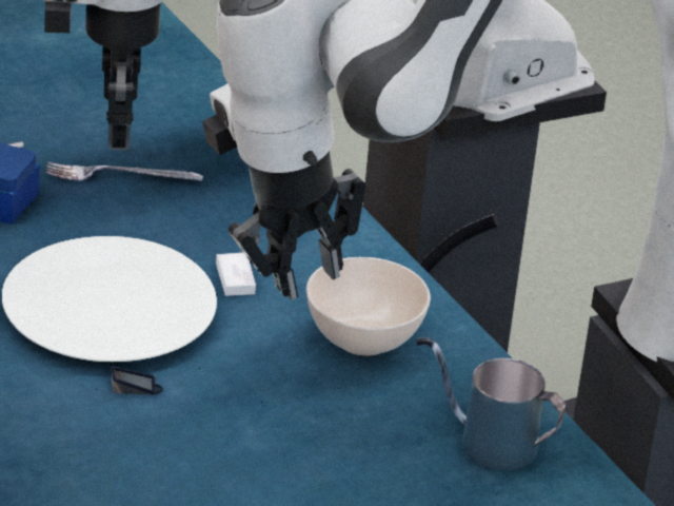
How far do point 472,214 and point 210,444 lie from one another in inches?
26.42

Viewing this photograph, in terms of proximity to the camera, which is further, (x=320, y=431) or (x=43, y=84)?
(x=43, y=84)

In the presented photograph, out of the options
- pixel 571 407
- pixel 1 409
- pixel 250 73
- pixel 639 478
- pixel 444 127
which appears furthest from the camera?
pixel 571 407

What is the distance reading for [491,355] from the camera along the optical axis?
2526 mm

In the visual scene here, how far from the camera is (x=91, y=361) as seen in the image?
2.469m

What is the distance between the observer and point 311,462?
2.369 meters

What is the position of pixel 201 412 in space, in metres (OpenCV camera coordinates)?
(-0.126, 0.149, 2.417)

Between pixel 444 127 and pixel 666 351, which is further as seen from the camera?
pixel 444 127

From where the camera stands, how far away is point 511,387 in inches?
94.81

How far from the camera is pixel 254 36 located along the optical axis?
2.211 m

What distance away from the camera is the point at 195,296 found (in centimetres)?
254.8

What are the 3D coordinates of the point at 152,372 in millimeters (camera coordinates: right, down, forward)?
(-175, 113, 2462)

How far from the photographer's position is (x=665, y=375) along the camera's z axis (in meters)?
2.499

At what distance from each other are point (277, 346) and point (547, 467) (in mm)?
299

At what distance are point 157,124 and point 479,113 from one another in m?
0.355

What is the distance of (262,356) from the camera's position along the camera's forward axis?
2.496 meters

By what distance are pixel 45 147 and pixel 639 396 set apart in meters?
0.701

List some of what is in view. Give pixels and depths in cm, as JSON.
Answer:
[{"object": "cream bowl", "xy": [359, 322], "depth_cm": 254.5}, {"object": "silver metal pitcher", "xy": [514, 403], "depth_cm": 233.8}, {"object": "small dark-framed wedge", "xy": [132, 382], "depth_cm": 243.4}, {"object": "small white box", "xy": [237, 270], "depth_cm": 259.3}, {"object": "white round plate", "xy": [81, 281], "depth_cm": 256.8}, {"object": "silver fork", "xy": [70, 175], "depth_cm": 272.8}]
